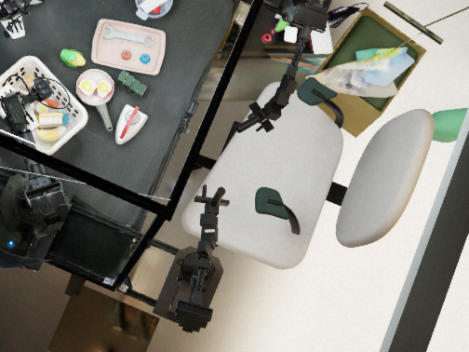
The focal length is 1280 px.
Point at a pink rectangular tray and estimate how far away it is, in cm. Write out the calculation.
Pixel: (113, 57)
Endpoints: (93, 39), (164, 54)
Size in the image = sqrt((164 - 93)^2 + (54 - 39)^2) = 73 px
Real size ≈ 22.7 cm
Depth = focal length * real size / size in the image = 1280 * 22.7 / 73 = 398.0 cm
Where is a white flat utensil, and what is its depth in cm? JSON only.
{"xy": [153, 0], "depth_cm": 400.0}
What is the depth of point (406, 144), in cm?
387.3
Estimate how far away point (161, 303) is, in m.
3.819
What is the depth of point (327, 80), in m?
4.463
